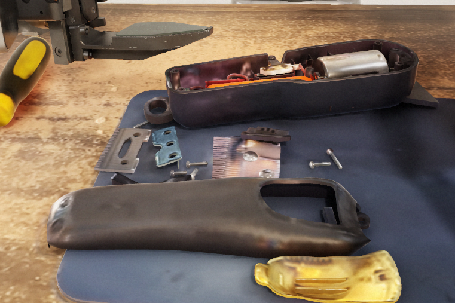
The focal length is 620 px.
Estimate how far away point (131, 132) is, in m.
0.373
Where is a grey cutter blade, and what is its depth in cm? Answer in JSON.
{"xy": [108, 155], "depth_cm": 35.4}
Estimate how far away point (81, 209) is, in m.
0.294
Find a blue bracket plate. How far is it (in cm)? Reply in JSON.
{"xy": [158, 135], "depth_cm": 36.4}
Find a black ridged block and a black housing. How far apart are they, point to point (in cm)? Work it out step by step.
Black ridged block: at (269, 134), depth ≈ 35.1 cm
Black housing: at (363, 80), depth ≈ 35.9 cm
Gap in the image plane ≈ 6.4 cm
Depth gap = 35.9 - 35.1 = 0.8 cm
Straight-line distance = sqrt(gap in the image plane^2 + depth gap^2) = sqrt(6.4^2 + 0.8^2) = 6.4 cm
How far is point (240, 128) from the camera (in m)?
0.375
